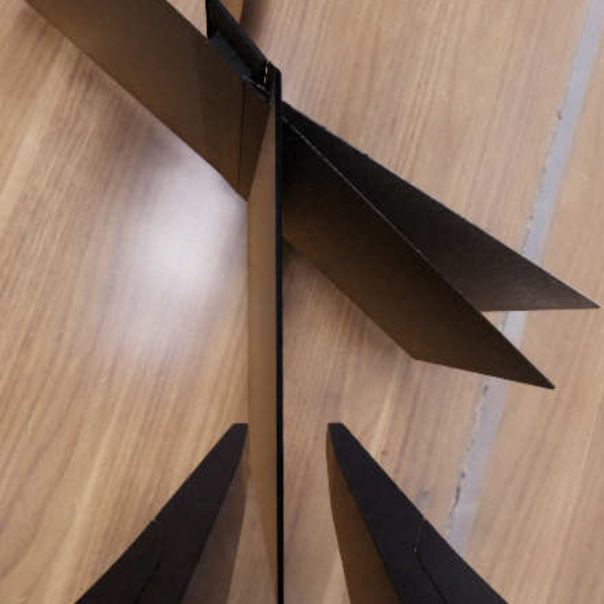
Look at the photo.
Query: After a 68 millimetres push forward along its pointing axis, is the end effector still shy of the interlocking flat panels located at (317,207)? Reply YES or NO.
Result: YES
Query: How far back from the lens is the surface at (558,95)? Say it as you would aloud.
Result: two hundred seventy-five millimetres
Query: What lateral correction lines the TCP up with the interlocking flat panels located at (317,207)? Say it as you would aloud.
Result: right by fourteen millimetres
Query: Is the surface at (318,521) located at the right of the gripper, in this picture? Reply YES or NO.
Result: YES
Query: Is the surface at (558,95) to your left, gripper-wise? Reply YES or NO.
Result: NO
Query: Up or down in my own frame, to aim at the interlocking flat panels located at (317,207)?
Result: up
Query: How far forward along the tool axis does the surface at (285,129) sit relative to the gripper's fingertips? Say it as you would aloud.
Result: sixty-five millimetres
